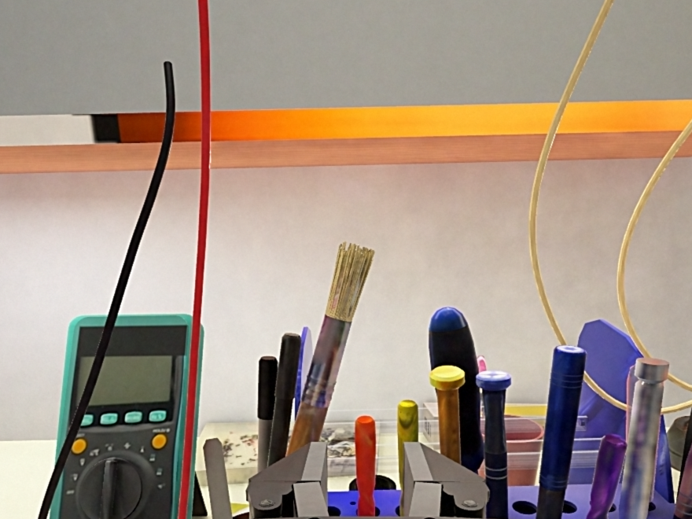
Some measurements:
(1) Give the horizontal offset in the image from the fingertips to the silver cylinder at x=642, y=419. (Unit: cm) A rough figure will do.
Solution: Relative to the jaws, the side-to-side position of the silver cylinder at x=642, y=419 is 12 cm right.
(2) Let me know the depth of the silver cylinder at x=642, y=419. (Unit: cm) A rough figure will do.
Solution: The distance from the camera to the silver cylinder at x=642, y=419 is 23 cm.
(3) Q: fingertip offset to the paint brush at x=351, y=276 in gripper frame? (Unit: cm) A rough figure will do.
Solution: Along the gripper's own axes, the paint brush at x=351, y=276 is offset from the fingertips by 1 cm left, 7 cm up and 4 cm forward.
(4) How far forward, along the gripper's axis, is the small orange-red screwdriver at x=362, y=471 from the tips of the jaws? (Unit: cm) A rough figure will do.
Solution: For the fingertips to be even with the small orange-red screwdriver at x=362, y=471, the arm must advance 5 cm.
